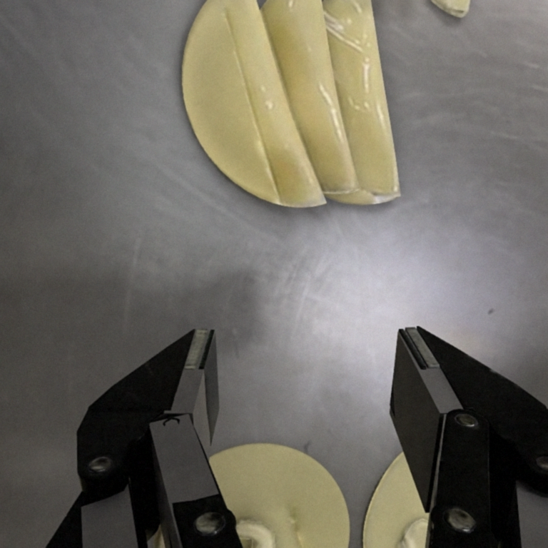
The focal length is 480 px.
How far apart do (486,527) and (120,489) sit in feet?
0.20

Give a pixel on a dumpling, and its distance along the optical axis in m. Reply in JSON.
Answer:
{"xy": [214, 73], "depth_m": 0.192}

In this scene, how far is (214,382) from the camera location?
0.13 meters

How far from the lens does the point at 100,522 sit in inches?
3.11

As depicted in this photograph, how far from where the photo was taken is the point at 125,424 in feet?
0.31

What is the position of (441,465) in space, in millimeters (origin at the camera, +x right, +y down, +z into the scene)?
(29, 34, 85)

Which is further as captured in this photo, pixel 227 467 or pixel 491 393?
pixel 227 467

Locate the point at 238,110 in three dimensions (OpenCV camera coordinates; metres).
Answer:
(-0.014, -0.065, 0.192)

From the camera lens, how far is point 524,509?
82 millimetres

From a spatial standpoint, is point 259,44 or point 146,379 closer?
point 146,379

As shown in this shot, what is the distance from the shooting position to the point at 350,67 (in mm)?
204

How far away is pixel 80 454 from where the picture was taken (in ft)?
0.29

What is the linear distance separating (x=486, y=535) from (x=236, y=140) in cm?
16.3

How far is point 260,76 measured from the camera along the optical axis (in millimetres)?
189

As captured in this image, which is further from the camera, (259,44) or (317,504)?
(317,504)

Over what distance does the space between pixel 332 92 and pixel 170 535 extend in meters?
0.17

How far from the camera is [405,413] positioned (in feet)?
0.41

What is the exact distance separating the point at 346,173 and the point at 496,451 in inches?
5.14
